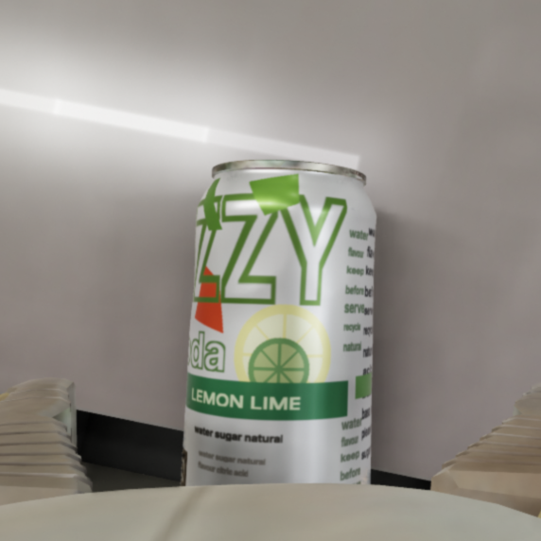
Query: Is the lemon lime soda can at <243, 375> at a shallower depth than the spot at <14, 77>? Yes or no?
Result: Yes
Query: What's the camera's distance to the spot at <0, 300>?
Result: Depth: 26.5 cm.
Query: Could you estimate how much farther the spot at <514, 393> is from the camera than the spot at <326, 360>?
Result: By about 4.7 cm.
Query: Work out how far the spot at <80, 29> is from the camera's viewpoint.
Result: I'd estimate 26.7 cm.
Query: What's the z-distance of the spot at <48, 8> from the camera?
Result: That's 26.9 cm.
